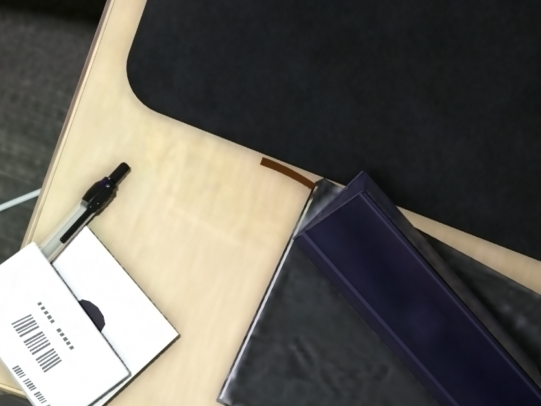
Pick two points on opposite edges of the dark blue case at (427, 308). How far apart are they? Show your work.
Physical size ≈ 5.8 cm
Endpoints: (387, 345), (460, 279)
Size in the image = sqrt((460 - 387)^2 + (345 - 279)^2) = 98 px
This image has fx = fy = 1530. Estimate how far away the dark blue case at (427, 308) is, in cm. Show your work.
Depth = focal length * physical size / size in the image = 1530 * 5.8 / 98 = 90.6 cm
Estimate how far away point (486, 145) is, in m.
0.94
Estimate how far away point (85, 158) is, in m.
0.87
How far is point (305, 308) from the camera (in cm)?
88.4
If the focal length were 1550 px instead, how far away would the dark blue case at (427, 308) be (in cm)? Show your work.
Depth = focal length * physical size / size in the image = 1550 * 5.8 / 98 = 91.7 cm
